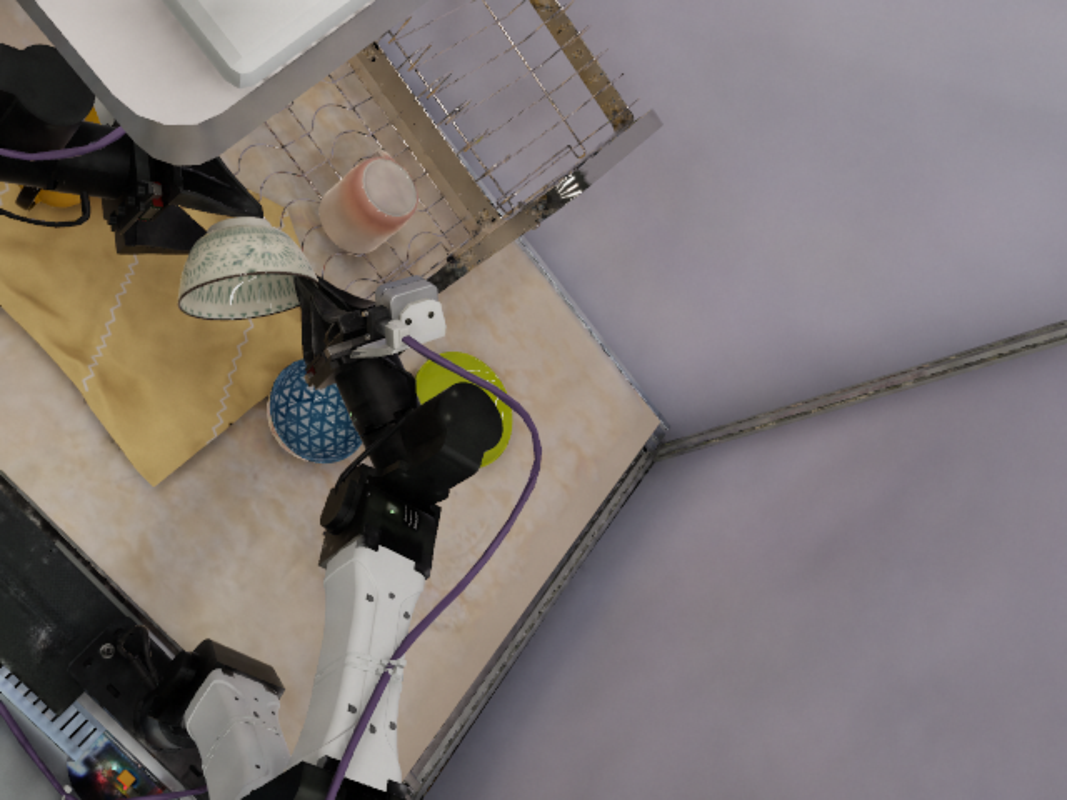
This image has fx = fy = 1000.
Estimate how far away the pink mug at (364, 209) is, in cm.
115.5
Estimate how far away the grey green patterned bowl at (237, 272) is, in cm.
78.9
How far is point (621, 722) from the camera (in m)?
1.055
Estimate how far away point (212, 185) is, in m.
0.817
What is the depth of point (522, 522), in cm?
129.8
